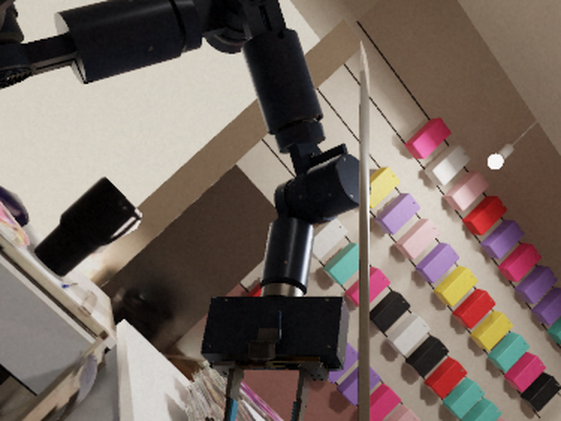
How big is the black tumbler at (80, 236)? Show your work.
Actual size ≈ 20.8 cm
Edges: (47, 267), (125, 196)
Size in the image = √((125 − 47)² + (267 − 196)²) = 105 px
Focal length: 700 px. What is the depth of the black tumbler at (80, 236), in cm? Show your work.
Distance from the camera = focal length × actual size / size in the image = 700 × 20.8 / 105 = 138.7 cm
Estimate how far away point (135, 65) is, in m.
0.84
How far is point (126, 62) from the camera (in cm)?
83.1
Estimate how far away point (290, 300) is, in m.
0.81
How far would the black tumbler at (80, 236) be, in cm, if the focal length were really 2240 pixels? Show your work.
Distance from the camera = focal length × actual size / size in the image = 2240 × 20.8 / 105 = 443.7 cm
